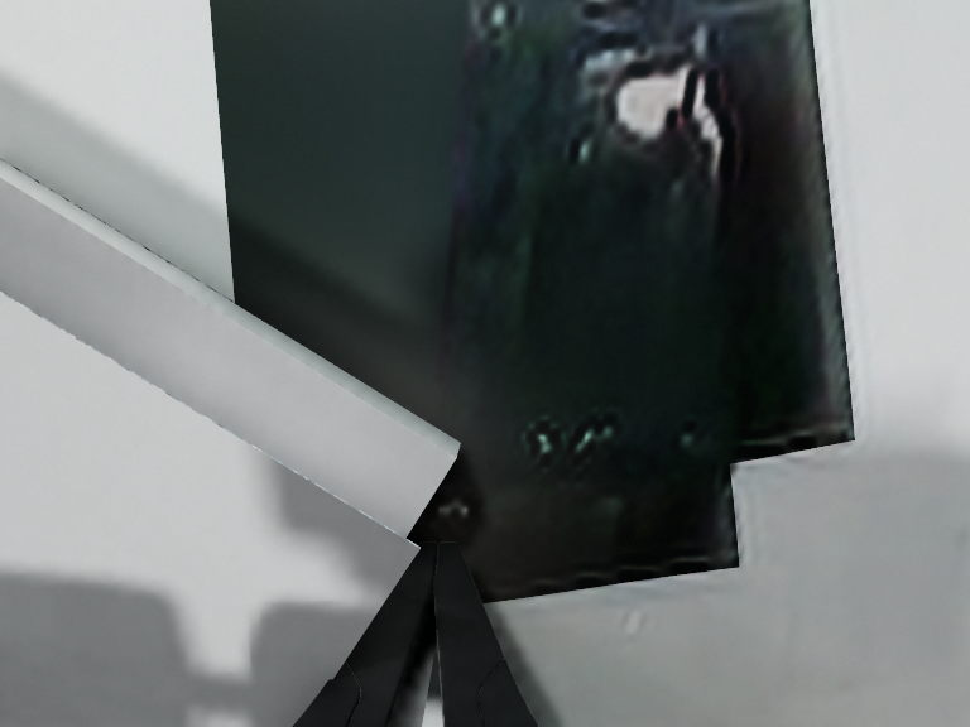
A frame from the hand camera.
Only counting the approach direction, point column 476, row 251 is forward of the fingertip plane by 3.4 centimetres.
Point column 951, row 509 sits 11.8 centimetres from the gripper's fingertips.
Relative to the end effector, point column 528, row 181 falls on the right.
